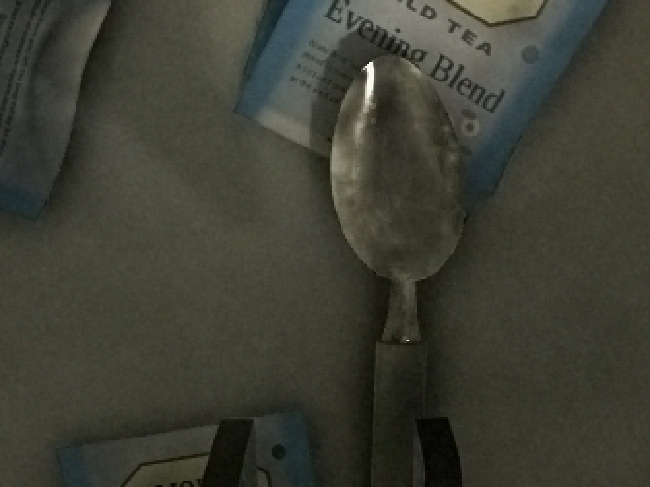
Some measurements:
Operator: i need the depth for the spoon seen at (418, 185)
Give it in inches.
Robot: 9.9 inches.
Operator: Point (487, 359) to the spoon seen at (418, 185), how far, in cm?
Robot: 4.9 centimetres.
